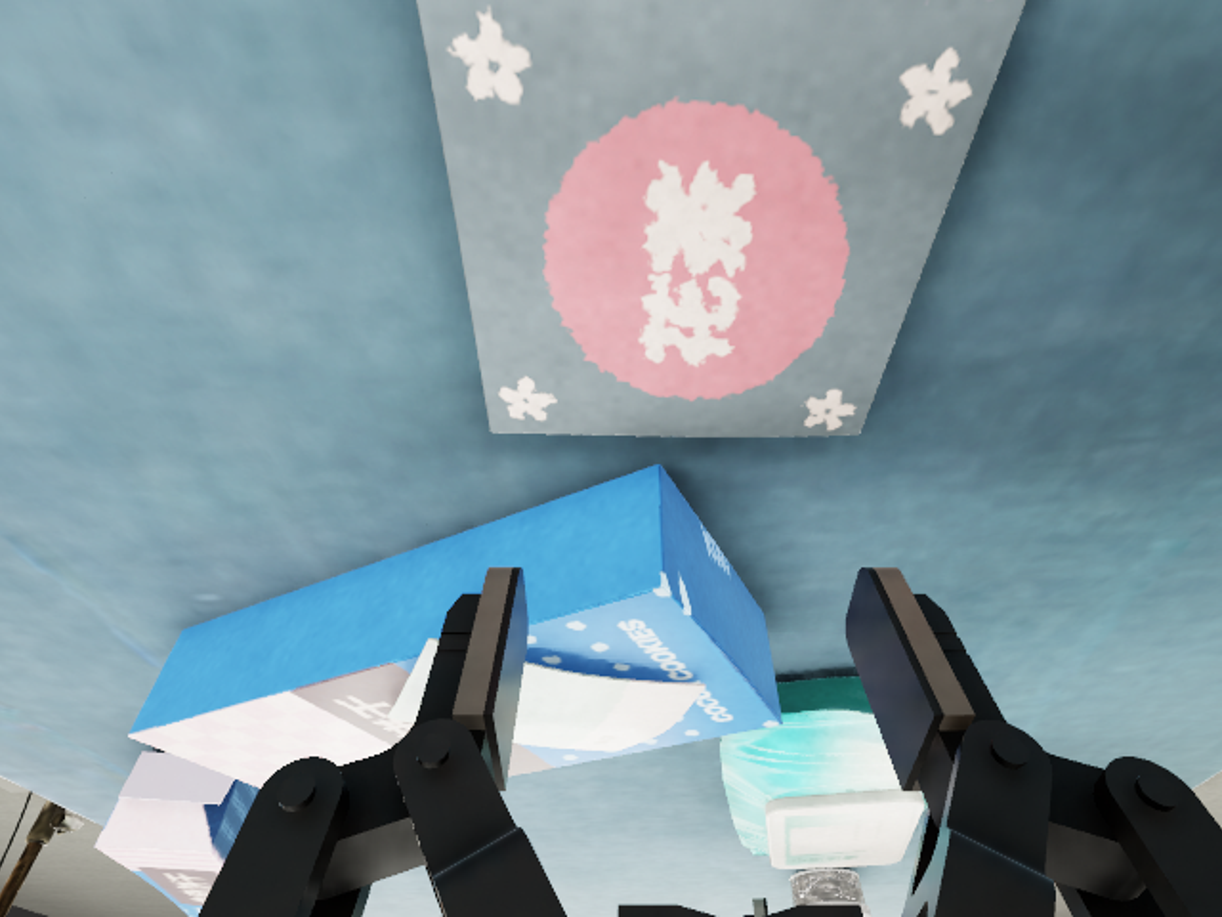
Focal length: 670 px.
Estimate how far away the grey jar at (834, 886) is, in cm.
51.7
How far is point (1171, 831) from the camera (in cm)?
9.1
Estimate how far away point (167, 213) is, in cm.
14.6
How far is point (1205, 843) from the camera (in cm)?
9.0
